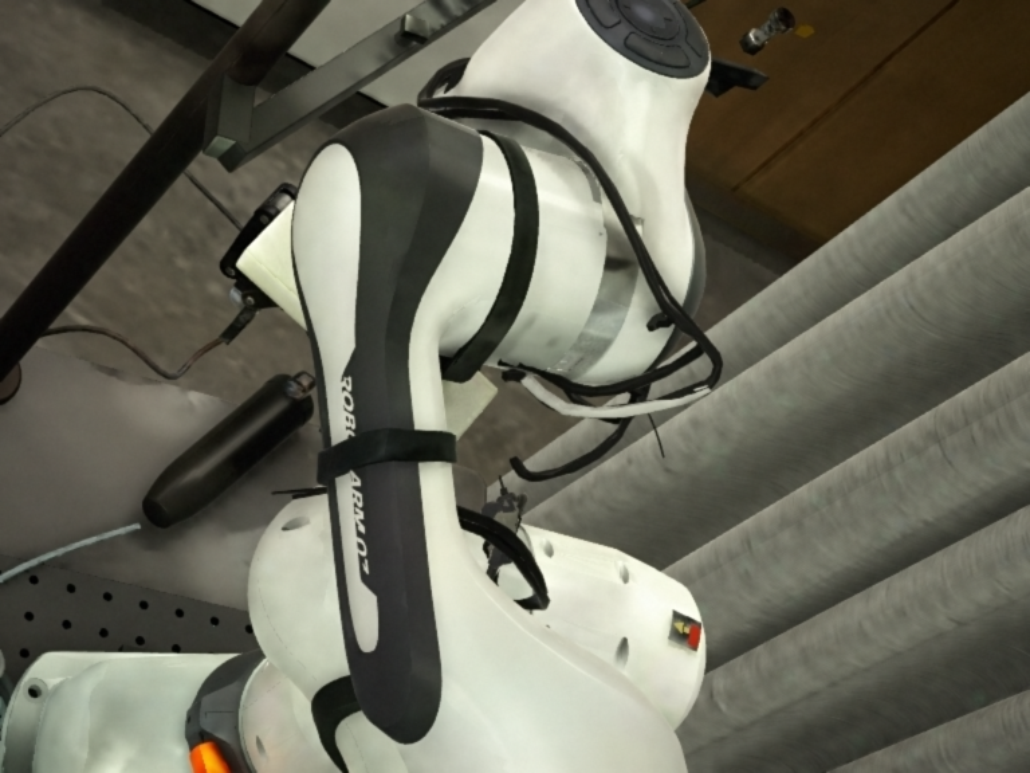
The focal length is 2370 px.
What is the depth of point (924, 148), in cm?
298.2
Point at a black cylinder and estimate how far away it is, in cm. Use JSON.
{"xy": [166, 501], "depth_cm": 158.2}
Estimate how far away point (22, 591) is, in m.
1.52
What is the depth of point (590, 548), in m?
1.25
